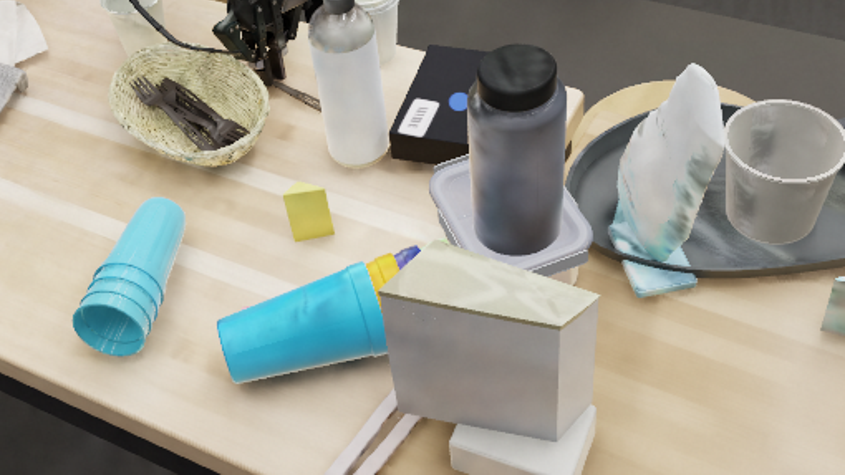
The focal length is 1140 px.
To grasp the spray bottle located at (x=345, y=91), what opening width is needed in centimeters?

7.0 cm

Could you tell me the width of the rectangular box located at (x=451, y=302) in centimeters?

17.9 cm

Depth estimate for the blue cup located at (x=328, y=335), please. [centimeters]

105.6 cm

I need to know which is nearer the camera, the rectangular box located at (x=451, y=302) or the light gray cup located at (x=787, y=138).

the rectangular box

